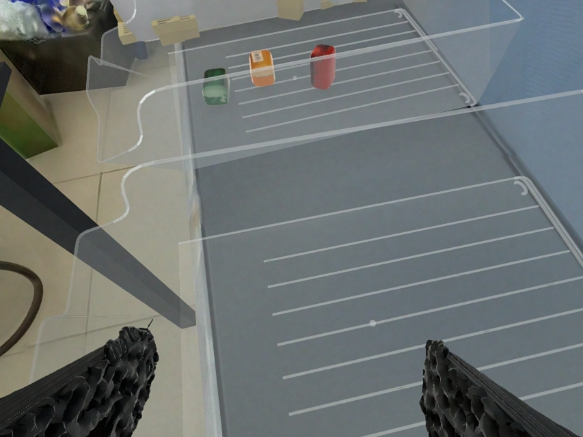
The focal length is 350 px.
The point at [16, 181] appears at a camera distance of 42.5 cm.
The distance from the camera to the point at [26, 149] comes out to 138.1 cm.
The estimated depth of the point at [83, 54] from the camera is 145.3 cm.
The camera is separated from the point at [106, 388] by 7.5 cm.
The depth of the point at [69, 29] is 137.7 cm.
Measured in 3D, the distance from the point at [16, 181] to the point at [83, 54] is 131.6 cm.
